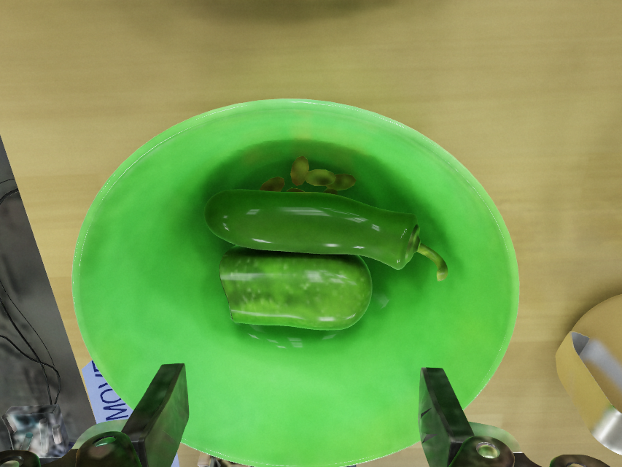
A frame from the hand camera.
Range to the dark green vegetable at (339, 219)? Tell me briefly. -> 198mm, roughly.
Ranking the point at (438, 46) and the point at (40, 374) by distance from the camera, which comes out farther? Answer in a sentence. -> That's the point at (40, 374).
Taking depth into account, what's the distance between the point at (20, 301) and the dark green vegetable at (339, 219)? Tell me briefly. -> Roughly 1217mm.
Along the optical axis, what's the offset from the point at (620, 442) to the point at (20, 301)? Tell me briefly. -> Around 991mm deeper.
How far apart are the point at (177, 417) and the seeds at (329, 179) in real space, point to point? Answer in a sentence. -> I'd say 116mm.
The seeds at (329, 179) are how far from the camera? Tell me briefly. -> Around 219mm.
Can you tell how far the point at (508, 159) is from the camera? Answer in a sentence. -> The camera is 221mm from the point at (508, 159).
